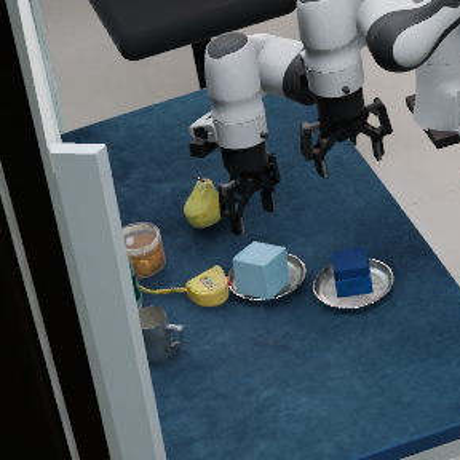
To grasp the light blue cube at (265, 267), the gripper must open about 0.1 m.
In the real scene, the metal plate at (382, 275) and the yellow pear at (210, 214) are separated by 0.4 m, point to point.
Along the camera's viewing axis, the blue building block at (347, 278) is 3.5 m out.
